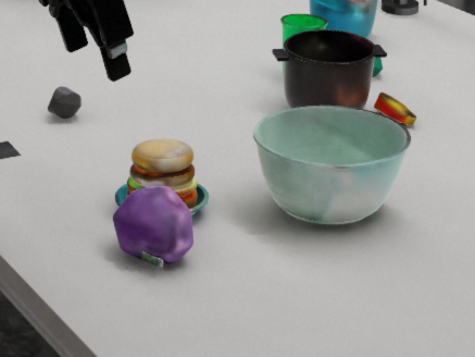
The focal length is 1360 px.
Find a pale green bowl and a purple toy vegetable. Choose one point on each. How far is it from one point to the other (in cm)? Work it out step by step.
Pale green bowl: at (341, 180), depth ≈ 133.5 cm
Purple toy vegetable: at (159, 216), depth ≈ 126.1 cm
Gap across the image ≈ 17.0 cm
Depth gap = 133.5 − 126.1 = 7.4 cm
Distance = √(gap across the image² + depth gap²) = √(17.0² + 7.4²) = 18.5 cm
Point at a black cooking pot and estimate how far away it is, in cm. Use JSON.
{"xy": [323, 56], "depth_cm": 175.3}
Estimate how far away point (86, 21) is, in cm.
122.7
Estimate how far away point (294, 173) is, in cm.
134.2
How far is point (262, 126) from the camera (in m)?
1.421
